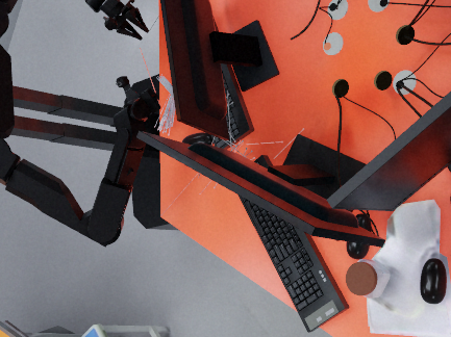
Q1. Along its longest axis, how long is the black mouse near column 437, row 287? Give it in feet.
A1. 0.4 ft

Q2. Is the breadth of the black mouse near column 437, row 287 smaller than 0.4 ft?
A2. yes

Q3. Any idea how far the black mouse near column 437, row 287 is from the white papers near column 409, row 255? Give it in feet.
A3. 0.4 ft

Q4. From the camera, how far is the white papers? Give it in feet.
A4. 6.2 ft

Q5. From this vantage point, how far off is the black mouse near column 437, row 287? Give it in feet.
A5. 5.9 ft

